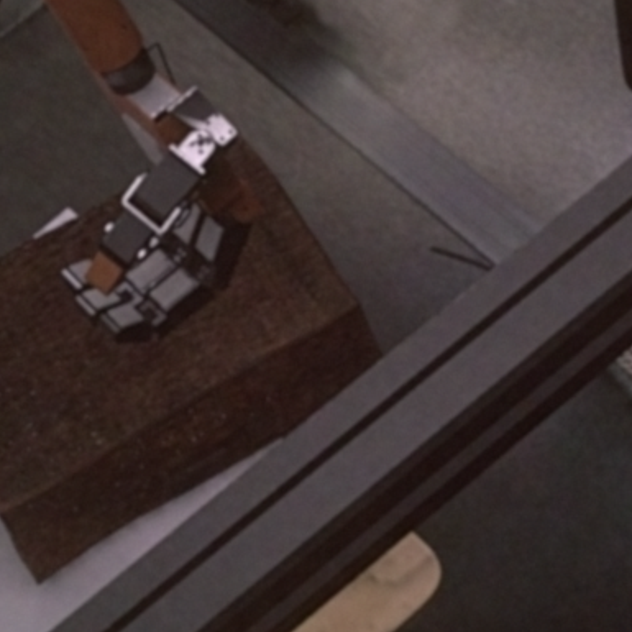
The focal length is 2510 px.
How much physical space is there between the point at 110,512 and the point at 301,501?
1.492 m

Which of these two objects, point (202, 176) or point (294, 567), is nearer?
point (294, 567)

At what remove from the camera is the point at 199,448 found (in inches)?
90.67

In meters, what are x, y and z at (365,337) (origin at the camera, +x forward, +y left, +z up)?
(2.315, -0.045, -0.020)

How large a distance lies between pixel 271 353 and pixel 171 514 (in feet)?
0.638

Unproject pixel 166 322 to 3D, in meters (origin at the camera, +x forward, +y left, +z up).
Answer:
(2.119, 0.126, -0.006)

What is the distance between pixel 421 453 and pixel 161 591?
0.096 metres

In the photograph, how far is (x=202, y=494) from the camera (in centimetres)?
234.7

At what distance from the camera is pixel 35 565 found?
2.302 m

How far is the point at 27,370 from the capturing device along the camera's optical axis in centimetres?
231.6

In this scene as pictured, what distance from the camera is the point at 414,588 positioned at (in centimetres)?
226.5

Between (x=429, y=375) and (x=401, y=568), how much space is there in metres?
1.447

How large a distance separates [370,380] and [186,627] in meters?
0.105

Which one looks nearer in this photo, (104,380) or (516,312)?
(516,312)

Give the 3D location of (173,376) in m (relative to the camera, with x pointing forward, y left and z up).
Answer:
(2.280, 0.130, -0.055)

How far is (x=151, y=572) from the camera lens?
2.709 ft

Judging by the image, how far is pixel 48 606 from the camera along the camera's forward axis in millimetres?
2318

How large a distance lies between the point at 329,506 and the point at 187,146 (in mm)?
1184

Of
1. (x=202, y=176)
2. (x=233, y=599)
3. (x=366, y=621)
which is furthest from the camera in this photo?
(x=366, y=621)

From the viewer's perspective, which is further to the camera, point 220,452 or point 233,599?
point 220,452

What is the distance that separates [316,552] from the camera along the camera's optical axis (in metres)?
0.822

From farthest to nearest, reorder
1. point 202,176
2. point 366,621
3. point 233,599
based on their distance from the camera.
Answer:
point 366,621 → point 202,176 → point 233,599

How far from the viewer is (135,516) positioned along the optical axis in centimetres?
233.2
